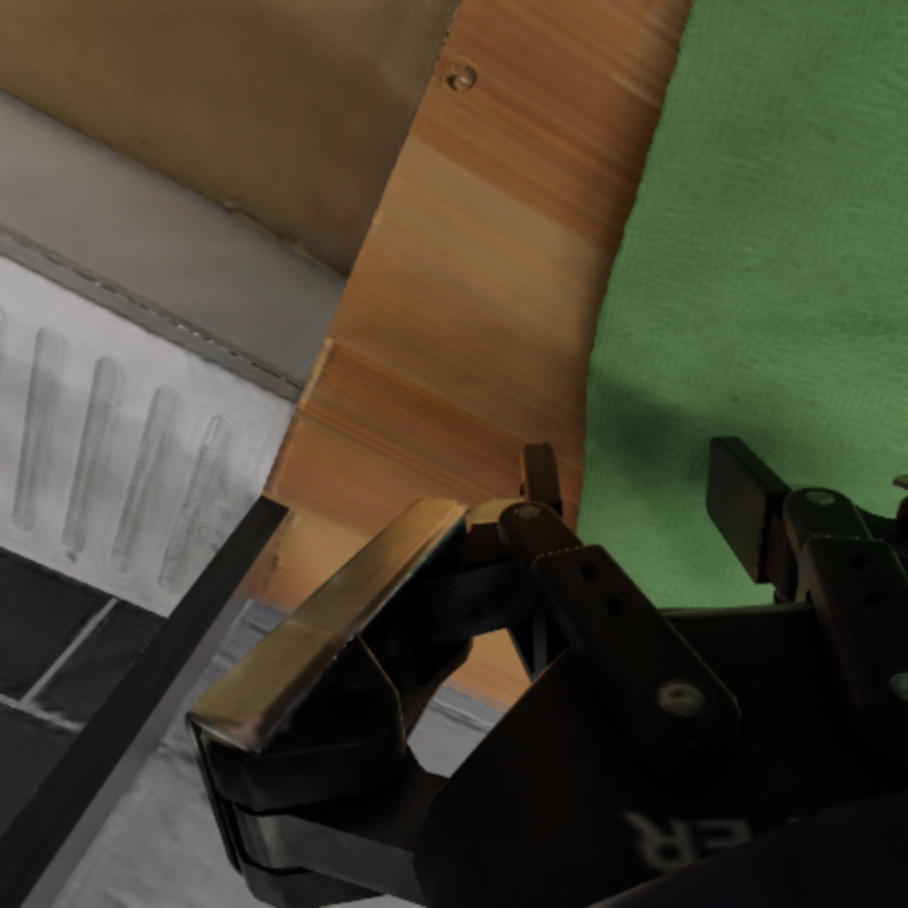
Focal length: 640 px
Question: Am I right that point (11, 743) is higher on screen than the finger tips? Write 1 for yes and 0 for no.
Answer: 0.

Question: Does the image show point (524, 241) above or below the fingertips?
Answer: Point (524, 241) appears above the fingertips in the image.

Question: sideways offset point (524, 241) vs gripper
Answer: Just about 2.8 cm to the left.

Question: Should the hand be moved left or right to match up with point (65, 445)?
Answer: Hmm, left.

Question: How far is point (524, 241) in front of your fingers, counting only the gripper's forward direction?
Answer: Estimated 1.2 cm.

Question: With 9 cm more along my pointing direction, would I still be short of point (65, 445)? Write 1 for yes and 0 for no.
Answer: 0

